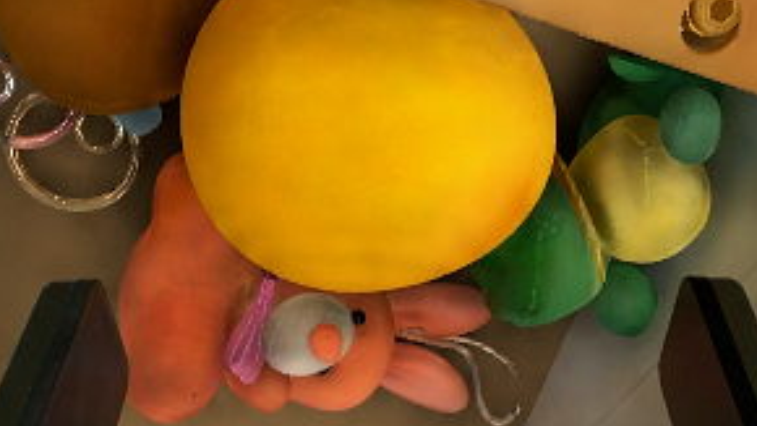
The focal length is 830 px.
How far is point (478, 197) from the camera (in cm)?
12.5
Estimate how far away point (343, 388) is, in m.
0.18
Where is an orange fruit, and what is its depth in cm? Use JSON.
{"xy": [439, 118], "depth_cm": 12.0}
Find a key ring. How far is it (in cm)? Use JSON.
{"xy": [19, 173], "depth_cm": 18.2}
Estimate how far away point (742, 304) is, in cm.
10.1
